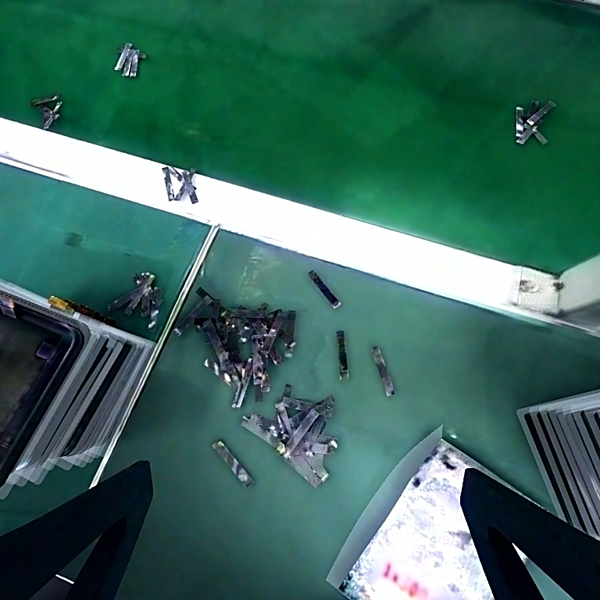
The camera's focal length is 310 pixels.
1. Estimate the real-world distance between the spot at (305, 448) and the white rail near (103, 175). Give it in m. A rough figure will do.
0.35m
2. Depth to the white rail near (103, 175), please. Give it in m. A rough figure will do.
0.34m
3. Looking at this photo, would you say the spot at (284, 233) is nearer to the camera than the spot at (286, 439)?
no
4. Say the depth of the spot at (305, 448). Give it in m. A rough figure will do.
0.26m
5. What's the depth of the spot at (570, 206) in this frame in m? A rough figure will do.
0.33m
